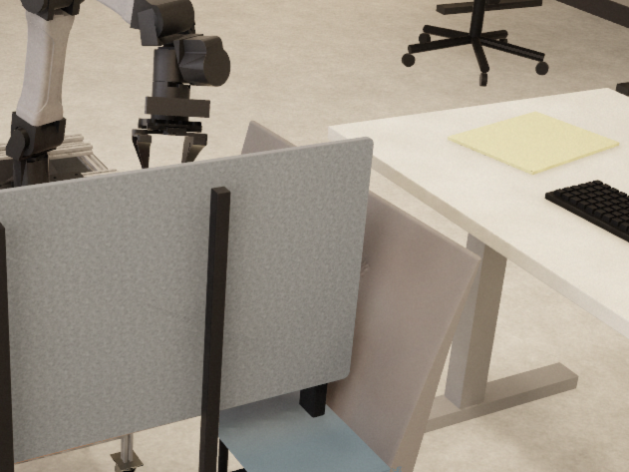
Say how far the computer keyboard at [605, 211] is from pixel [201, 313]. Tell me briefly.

About 0.77 metres, straight-line.

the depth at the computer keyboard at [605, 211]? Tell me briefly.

I'd estimate 2.03 metres.

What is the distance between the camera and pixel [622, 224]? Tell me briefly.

Around 1.98 metres.

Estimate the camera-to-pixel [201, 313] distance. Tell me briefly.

1.65 metres from the camera.

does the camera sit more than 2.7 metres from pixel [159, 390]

No.

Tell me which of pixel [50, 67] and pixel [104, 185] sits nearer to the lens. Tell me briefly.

Looks like pixel [104, 185].

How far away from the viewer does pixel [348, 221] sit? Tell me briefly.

1.72 metres.

